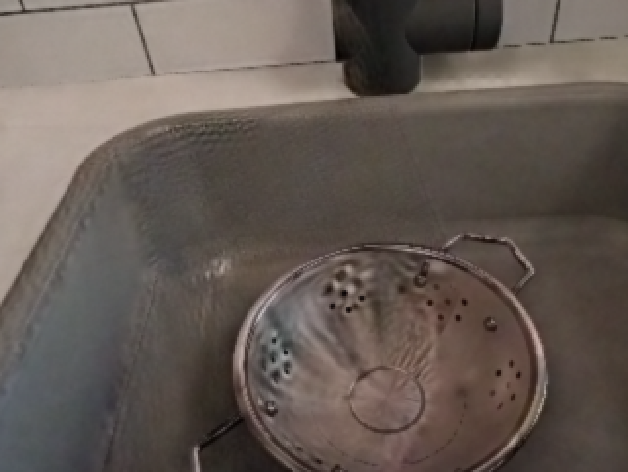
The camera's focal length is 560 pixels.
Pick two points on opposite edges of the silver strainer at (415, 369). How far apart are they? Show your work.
Real span ≈ 9.7 cm
Opposite edges: (235, 391), (545, 354)
Span in the image = √((545 - 235)² + (391 - 354)²) = 312 px
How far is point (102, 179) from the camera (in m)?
0.203
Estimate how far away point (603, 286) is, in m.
0.238
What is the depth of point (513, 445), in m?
0.151
